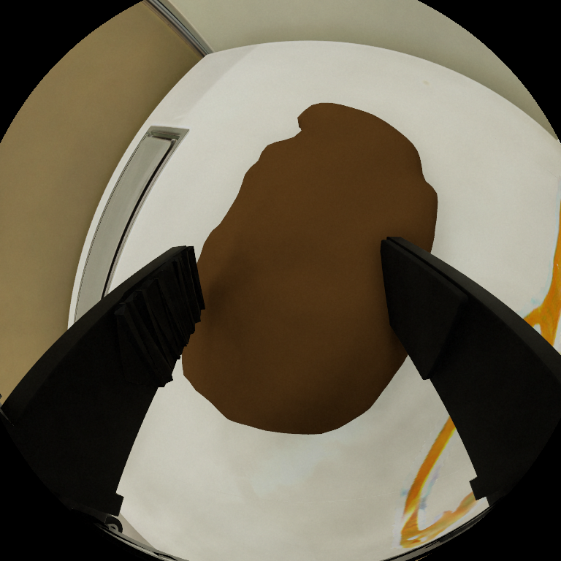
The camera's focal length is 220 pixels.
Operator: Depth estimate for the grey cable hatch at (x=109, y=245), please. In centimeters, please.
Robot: Approximately 23.2 centimeters.
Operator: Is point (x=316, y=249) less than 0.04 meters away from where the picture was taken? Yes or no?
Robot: No.
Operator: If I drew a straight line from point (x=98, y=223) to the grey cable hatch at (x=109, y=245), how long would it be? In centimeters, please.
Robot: Approximately 9.0 centimeters.
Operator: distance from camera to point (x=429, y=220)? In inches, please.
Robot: Approximately 3.1 inches.
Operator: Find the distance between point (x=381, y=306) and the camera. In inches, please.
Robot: Approximately 2.9 inches.
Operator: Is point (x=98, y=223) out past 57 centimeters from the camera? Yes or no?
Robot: No.
